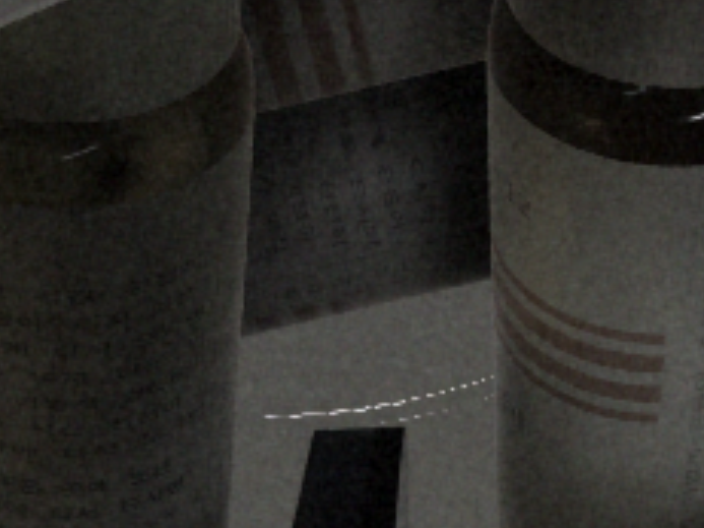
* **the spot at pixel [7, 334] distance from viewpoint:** 11 cm
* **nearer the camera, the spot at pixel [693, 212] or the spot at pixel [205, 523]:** the spot at pixel [693, 212]
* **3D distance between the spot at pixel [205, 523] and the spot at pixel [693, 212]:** 4 cm
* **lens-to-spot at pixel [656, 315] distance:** 12 cm
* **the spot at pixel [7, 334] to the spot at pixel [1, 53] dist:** 2 cm
